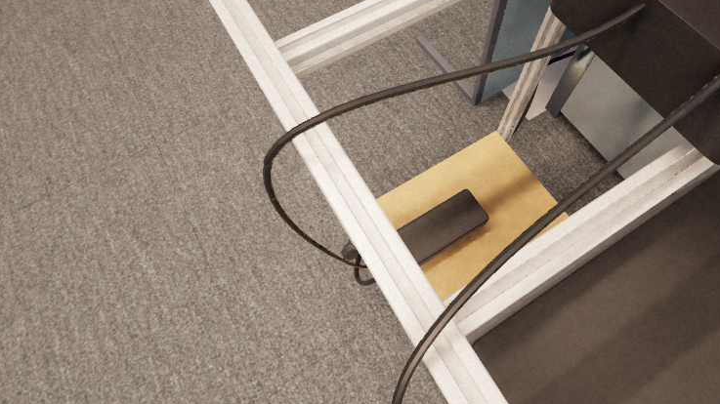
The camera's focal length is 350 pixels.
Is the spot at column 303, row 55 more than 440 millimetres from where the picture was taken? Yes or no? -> no
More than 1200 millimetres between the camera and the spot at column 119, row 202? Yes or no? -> no
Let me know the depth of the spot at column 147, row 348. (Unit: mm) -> about 689 millimetres
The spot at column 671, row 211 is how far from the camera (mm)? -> about 225 millimetres
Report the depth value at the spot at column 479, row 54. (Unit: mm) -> about 845 millimetres
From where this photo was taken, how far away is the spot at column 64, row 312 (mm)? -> about 739 millimetres
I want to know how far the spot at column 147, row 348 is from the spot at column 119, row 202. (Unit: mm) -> about 319 millimetres
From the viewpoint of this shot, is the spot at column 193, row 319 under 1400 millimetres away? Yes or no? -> yes
